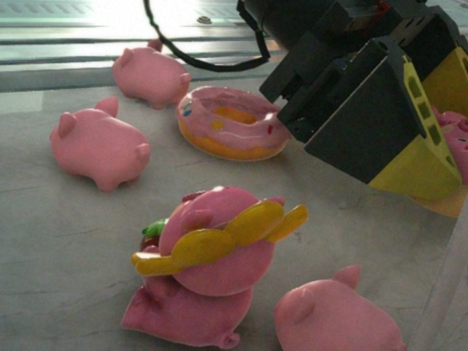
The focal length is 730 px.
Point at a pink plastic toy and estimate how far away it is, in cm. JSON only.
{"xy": [118, 145], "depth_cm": 30.7}
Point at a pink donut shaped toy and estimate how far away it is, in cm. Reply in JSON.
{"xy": [219, 134], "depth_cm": 36.0}
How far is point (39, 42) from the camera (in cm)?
45.9
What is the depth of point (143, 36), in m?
0.509
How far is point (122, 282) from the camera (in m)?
0.265
